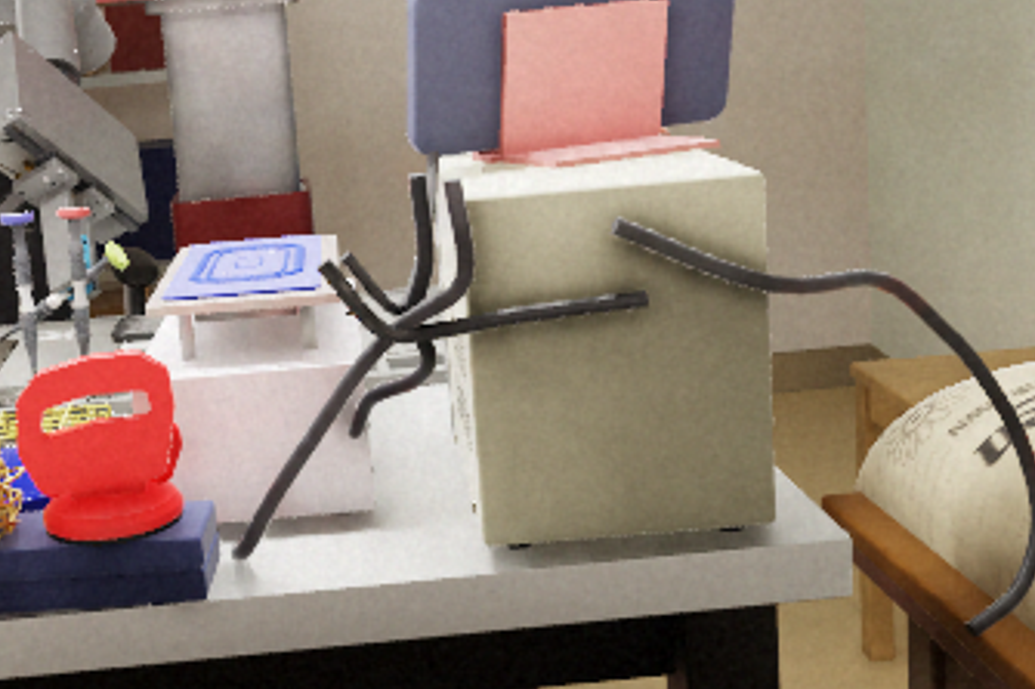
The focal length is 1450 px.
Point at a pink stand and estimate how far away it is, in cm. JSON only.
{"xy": [582, 112], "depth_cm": 67.0}
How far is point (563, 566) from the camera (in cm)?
57.6
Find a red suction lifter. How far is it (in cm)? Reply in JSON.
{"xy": [100, 480], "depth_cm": 57.6}
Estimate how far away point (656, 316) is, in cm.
56.8
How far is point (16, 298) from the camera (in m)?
2.582
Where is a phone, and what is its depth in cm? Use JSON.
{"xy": [446, 10], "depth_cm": 63.1}
